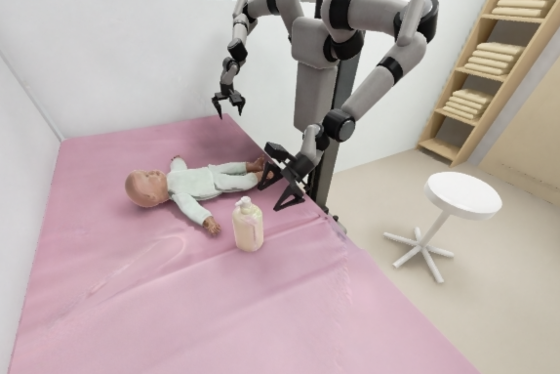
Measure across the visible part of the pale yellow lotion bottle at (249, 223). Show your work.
Real size ≈ 7.5 cm
Endpoints: (233, 224), (262, 223)
Apparent size = √((262 - 233)² + (224 - 223)²) = 29 px
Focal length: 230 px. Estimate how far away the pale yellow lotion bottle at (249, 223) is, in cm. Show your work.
Depth = focal length × real size / apparent size = 230 × 7.5 / 29 = 59.5 cm
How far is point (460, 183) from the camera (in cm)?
123.3
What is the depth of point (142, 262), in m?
0.627
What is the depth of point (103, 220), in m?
0.733
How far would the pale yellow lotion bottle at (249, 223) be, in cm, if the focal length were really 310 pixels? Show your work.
Depth = focal length × real size / apparent size = 310 × 7.5 / 29 = 80.2 cm
